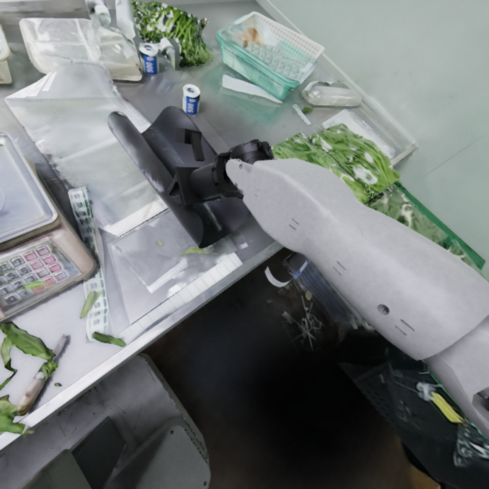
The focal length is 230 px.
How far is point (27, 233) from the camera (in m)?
0.432
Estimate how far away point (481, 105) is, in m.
0.834
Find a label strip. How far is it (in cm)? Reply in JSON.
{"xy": [93, 244], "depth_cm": 55.2}
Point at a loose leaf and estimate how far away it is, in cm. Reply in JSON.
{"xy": [24, 343], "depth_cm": 45.0}
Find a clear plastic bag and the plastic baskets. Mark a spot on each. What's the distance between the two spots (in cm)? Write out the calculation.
Clear plastic bag: at (161, 270), depth ≈ 57.1 cm
Plastic baskets: at (283, 63), depth ≈ 84.6 cm
Offset across the image ≈ 79.3 cm
Depth offset = 84.6 − 57.1 = 27.5 cm
Total distance = √(offset across the image² + depth offset²) = √(79.3² + 27.5²) = 83.9 cm
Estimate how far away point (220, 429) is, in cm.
110.9
